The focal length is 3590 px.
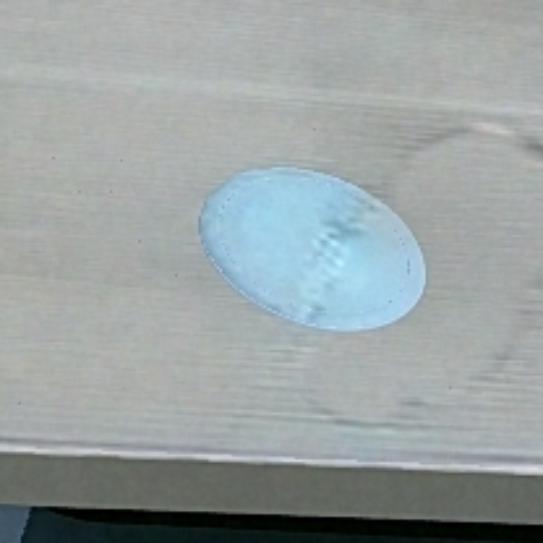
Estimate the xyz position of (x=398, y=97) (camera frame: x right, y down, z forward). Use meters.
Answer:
(0.044, -0.061, 1.252)

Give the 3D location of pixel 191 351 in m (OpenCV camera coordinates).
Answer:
(-0.025, 0.025, 1.127)

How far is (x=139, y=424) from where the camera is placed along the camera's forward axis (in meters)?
1.096

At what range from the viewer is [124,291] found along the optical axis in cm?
113.9

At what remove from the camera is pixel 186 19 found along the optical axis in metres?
1.252

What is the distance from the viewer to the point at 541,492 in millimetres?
1138

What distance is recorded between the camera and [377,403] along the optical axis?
1.133 meters

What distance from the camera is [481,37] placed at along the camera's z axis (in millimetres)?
1292

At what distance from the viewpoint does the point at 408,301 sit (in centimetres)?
117.1

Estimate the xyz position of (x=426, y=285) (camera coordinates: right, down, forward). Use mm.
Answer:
(51, 5, 1182)

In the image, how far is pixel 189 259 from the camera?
115.9 centimetres

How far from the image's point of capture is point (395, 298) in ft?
3.839
